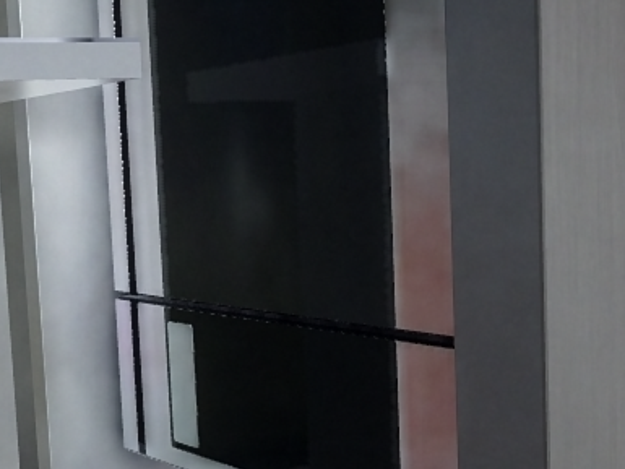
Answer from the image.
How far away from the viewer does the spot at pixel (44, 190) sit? 73.8 cm.
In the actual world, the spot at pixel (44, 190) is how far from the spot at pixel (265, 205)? 17.7 cm.
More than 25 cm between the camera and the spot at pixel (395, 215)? Yes.
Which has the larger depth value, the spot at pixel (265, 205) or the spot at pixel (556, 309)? The spot at pixel (265, 205).
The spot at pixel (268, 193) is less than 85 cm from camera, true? Yes.
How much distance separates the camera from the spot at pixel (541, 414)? 39.4 cm.
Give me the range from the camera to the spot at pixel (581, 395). 40.1 cm.
